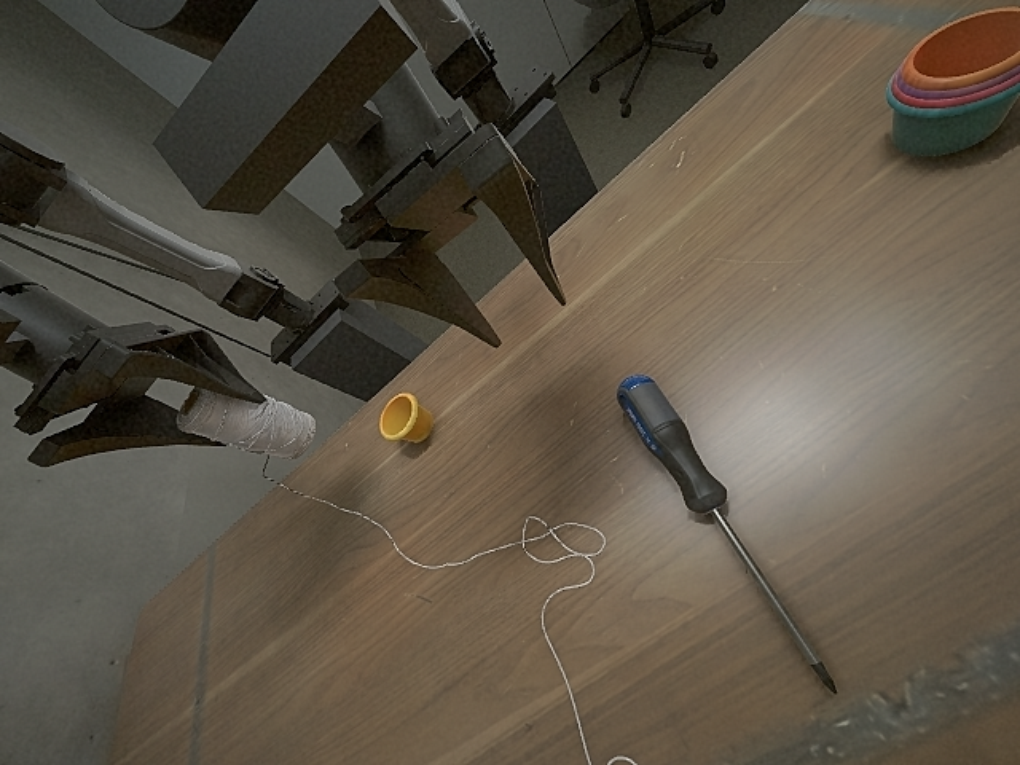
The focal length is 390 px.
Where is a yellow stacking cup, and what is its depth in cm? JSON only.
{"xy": [419, 421], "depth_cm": 43.4}
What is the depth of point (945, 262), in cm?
25.6
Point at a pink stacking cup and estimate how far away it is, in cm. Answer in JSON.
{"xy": [1004, 86], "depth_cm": 23.4}
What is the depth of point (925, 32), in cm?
32.4
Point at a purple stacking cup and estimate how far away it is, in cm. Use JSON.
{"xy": [914, 93], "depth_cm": 25.8}
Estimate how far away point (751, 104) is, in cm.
39.1
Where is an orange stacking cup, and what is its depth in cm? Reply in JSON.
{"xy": [980, 42], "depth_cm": 25.7}
